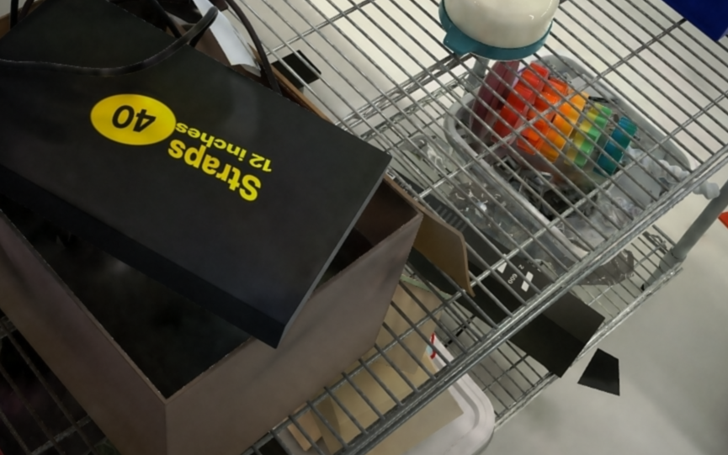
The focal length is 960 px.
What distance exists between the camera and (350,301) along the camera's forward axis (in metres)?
0.682

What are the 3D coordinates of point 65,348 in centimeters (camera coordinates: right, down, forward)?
(-21.5, 8.7, 68.6)

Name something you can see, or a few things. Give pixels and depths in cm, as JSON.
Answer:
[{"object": "white strip", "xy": [222, 31], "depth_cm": 69.2}, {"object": "black box", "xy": [162, 182], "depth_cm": 58.2}]

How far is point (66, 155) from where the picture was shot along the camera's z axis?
0.575 metres

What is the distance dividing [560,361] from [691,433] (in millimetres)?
334

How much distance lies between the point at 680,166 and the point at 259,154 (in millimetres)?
1176

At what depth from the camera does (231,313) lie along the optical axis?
0.563 m

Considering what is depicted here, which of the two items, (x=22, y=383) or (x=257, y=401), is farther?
(x=22, y=383)

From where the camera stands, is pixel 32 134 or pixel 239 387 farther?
pixel 239 387

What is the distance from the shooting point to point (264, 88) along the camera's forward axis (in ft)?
2.123

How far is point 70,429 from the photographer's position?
0.760m

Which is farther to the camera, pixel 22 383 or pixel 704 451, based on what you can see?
pixel 704 451

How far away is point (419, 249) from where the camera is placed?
0.832m

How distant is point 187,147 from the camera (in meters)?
0.602

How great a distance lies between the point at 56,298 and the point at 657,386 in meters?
1.300

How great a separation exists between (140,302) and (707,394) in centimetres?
129.6

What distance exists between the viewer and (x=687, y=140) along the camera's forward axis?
200.8 centimetres

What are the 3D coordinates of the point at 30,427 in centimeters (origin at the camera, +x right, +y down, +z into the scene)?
(-32.1, 19.3, 91.8)
